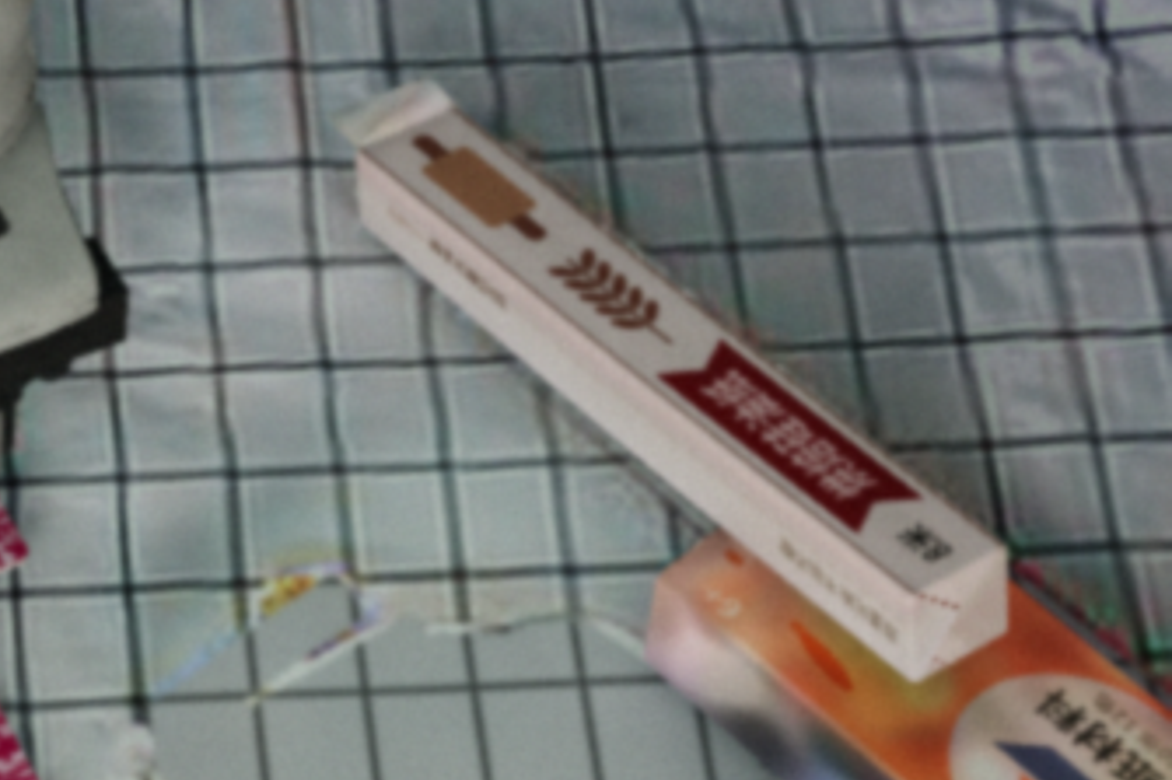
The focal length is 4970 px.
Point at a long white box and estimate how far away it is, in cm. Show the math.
Location: (498, 257)
Endpoints: (614, 437), (712, 315)
Size in pixels = sqrt((712 - 614)**2 + (437 - 315)**2) = 156 px
Real size ~ 5.4 cm
Depth = focal length * real size / size in pixels = 4970 * 5.4 / 156 = 172.0 cm
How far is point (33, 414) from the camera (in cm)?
176.8
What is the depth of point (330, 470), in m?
1.759
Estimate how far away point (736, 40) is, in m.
1.880
